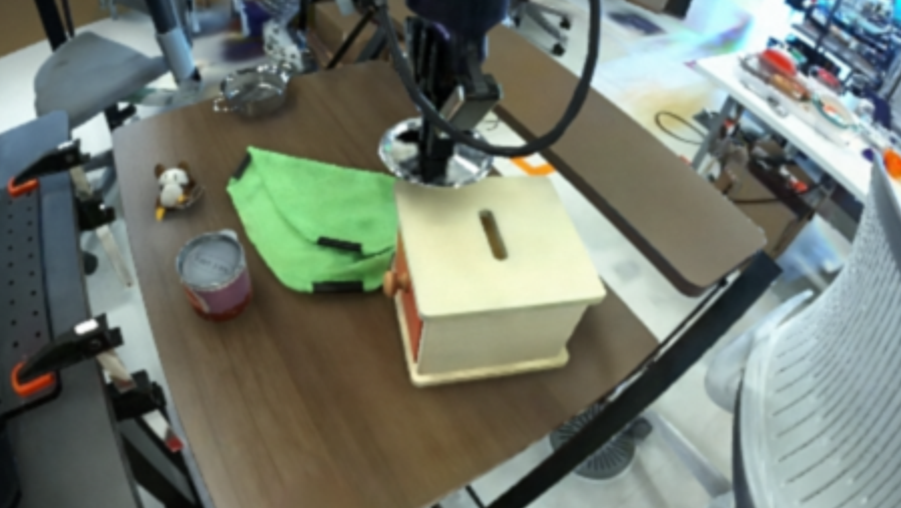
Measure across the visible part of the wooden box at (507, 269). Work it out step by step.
Actual size: about 17.5 cm
Opposite edges: (383, 287), (589, 258)
Size in pixels = sqrt((589 - 383)^2 + (287 - 258)^2) = 208 px
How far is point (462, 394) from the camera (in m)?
0.453
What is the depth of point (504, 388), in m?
0.463
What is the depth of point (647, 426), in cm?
116.2
